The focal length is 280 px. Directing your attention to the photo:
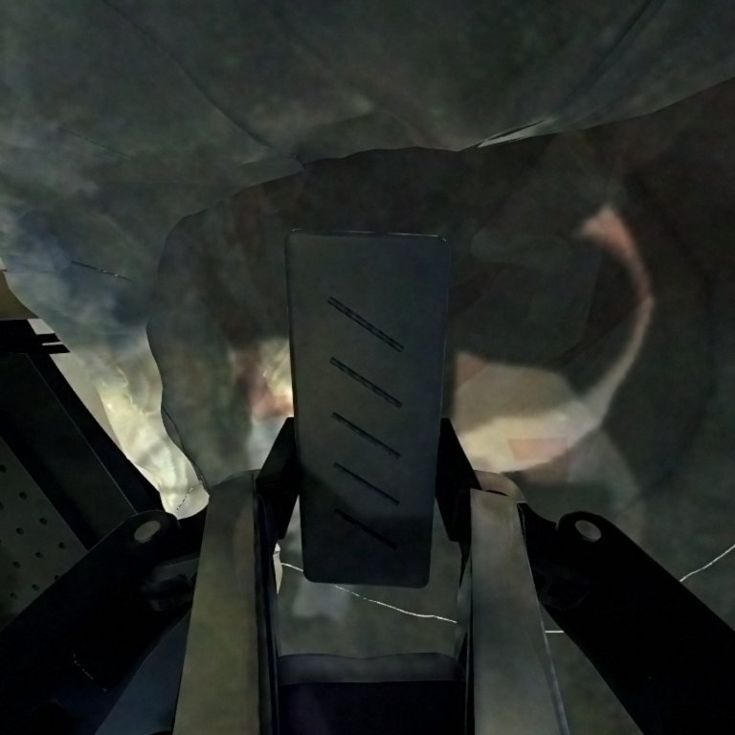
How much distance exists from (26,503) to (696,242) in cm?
49.3

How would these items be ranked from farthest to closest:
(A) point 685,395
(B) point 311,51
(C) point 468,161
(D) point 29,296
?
(A) point 685,395, (C) point 468,161, (D) point 29,296, (B) point 311,51

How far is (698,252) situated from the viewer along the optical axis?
0.499ft

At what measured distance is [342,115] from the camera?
84mm

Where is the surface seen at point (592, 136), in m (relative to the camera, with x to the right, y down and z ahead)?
(0.114, -0.117, 0.143)

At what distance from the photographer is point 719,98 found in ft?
0.376

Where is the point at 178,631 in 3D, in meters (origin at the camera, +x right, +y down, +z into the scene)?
(-0.184, 0.256, 0.276)

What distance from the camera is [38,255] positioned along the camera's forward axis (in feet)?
0.277

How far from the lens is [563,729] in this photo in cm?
3.5

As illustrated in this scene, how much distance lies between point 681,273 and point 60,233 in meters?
0.278

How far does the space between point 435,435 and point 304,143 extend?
0.118 meters

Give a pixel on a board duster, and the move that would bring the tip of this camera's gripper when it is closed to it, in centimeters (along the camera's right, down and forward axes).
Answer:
[374,511], offset (0.2, 2.3, -2.0)

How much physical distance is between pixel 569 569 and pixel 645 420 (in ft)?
0.579

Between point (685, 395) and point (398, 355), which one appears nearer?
point (398, 355)

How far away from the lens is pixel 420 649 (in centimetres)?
15.9

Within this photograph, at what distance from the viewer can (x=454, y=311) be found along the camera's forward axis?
0.177 m

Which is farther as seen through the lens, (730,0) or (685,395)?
(685,395)

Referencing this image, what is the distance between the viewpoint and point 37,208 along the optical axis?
7.6 cm
